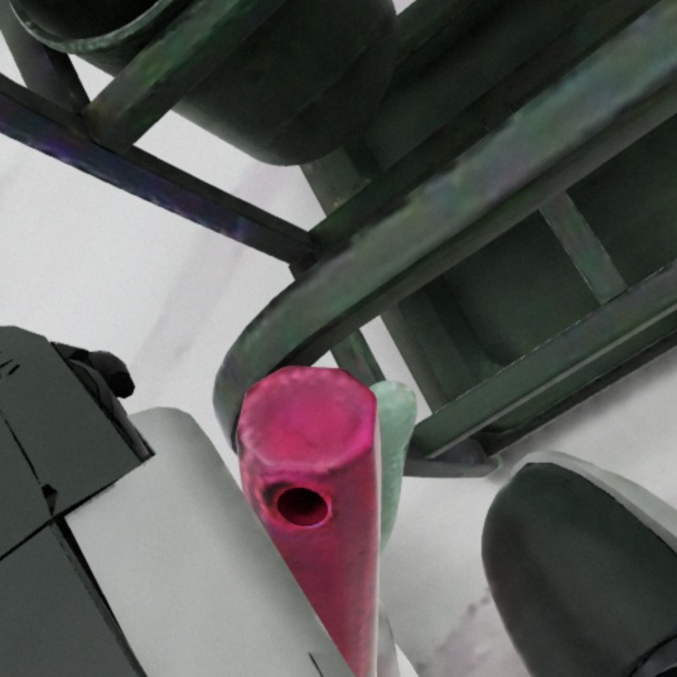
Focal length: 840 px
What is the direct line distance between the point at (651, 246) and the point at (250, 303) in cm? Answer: 18.4 centimeters.
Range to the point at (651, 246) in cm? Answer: 30.5 centimeters.
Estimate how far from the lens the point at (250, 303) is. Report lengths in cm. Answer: 40.0 centimeters.
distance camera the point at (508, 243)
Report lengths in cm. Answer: 33.1 centimeters.
